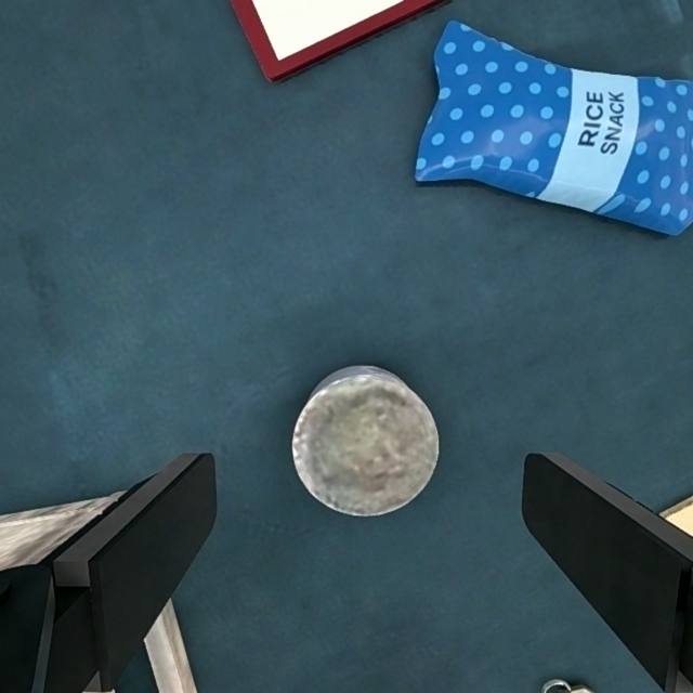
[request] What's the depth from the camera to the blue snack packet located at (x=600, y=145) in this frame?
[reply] The depth is 0.115 m.
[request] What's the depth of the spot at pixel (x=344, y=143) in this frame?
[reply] The depth is 0.131 m.
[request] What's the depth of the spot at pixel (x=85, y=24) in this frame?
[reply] The depth is 0.125 m.
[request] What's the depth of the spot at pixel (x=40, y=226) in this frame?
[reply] The depth is 0.134 m.
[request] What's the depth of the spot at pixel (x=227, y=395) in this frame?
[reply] The depth is 0.143 m.
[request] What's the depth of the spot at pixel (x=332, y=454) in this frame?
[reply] The depth is 0.116 m.
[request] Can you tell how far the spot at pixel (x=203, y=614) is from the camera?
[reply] About 0.155 m.
